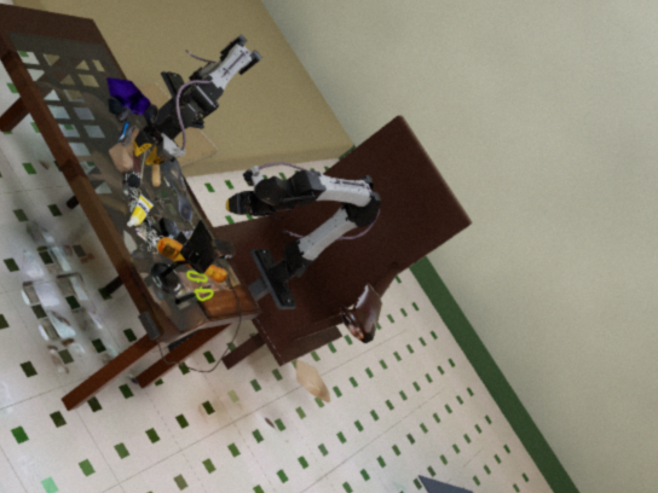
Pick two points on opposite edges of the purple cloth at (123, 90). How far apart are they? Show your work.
Physical size: about 14.7 cm
Edges: (108, 77), (146, 110)
Size in the image = sqrt((146 - 108)^2 + (110 - 77)^2) = 50 px
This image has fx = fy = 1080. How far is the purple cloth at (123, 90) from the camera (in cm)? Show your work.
Depth = focal length * physical size / size in the image = 1080 * 14.7 / 50 = 317.5 cm
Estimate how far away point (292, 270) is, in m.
3.25
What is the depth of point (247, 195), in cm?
297.1
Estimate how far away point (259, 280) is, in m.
3.33
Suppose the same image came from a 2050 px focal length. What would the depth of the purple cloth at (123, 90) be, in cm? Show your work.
Depth = focal length * physical size / size in the image = 2050 * 14.7 / 50 = 602.7 cm
